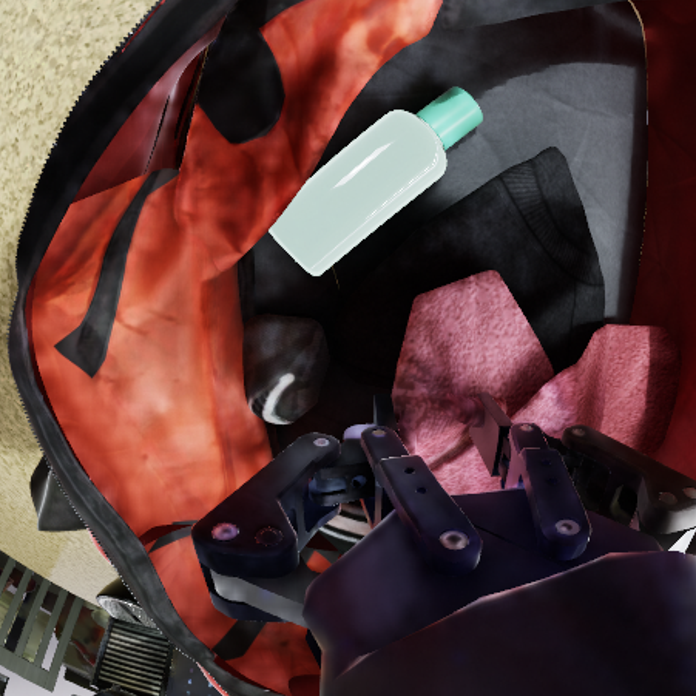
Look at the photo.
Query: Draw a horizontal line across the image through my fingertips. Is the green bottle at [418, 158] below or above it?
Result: above
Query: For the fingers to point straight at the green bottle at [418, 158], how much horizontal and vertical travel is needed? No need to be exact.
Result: left by 1 cm / up by 11 cm
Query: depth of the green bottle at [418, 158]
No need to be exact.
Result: 16 cm
